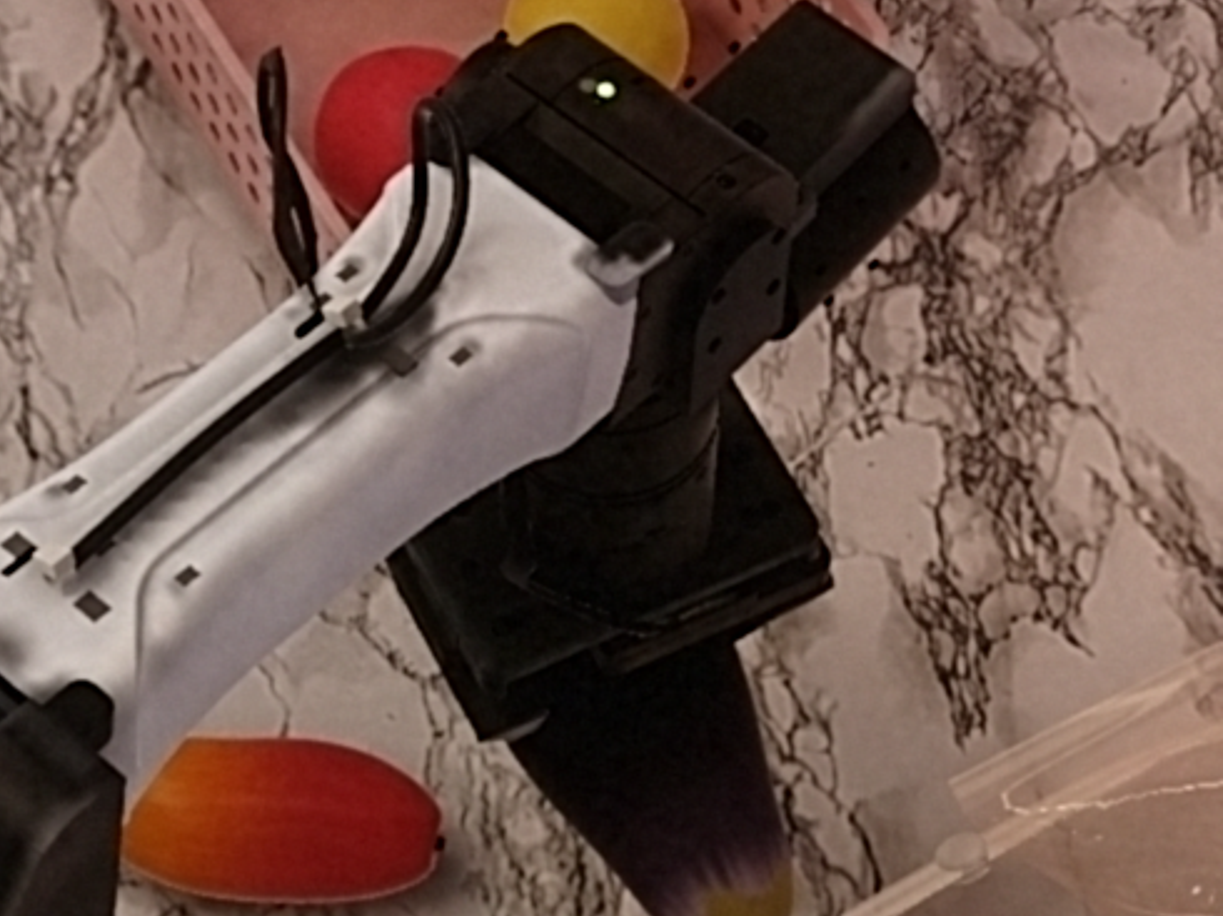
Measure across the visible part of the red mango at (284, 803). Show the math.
True span ≈ 5.1 cm
Edges: (280, 900), (287, 736)
Span in the image = √((287 - 280)² + (900 - 736)²) = 164 px
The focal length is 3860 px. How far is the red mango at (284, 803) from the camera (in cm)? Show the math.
Depth = focal length · true span / span in the image = 3860 · 5.1 / 164 = 120.0 cm
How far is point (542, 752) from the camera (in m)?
1.102
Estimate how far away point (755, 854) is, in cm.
108.7
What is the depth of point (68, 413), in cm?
130.9
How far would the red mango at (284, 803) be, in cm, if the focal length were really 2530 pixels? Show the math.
Depth = focal length · true span / span in the image = 2530 · 5.1 / 164 = 78.7 cm
